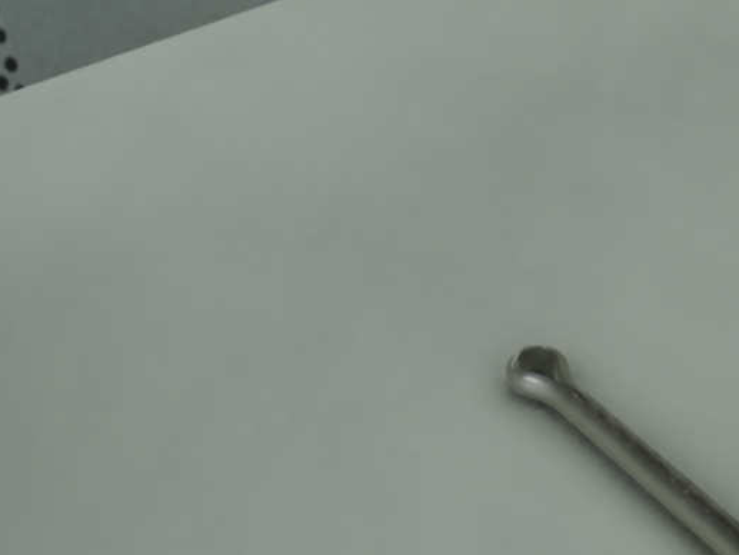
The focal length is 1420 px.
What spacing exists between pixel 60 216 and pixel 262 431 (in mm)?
61

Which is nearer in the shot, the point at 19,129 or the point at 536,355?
the point at 536,355

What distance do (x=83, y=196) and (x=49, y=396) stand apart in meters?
0.047

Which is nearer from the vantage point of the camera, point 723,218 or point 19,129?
point 723,218

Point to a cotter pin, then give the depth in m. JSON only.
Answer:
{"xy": [698, 518], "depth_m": 0.158}

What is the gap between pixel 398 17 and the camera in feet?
0.868

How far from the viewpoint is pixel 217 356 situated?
0.191 m

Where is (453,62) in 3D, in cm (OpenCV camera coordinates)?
(1.5, -3.8, 25.0)

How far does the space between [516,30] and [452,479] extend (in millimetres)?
112

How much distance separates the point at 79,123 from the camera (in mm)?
243

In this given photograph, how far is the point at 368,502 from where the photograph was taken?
0.551 ft

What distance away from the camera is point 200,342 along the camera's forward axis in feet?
0.635

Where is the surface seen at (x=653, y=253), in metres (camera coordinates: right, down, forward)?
(0.040, -0.003, 0.202)

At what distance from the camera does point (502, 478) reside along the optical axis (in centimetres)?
17.0

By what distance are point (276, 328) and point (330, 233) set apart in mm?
22

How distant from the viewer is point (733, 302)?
19.2 cm

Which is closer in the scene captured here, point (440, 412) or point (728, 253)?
point (440, 412)

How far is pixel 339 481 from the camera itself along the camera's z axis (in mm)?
171
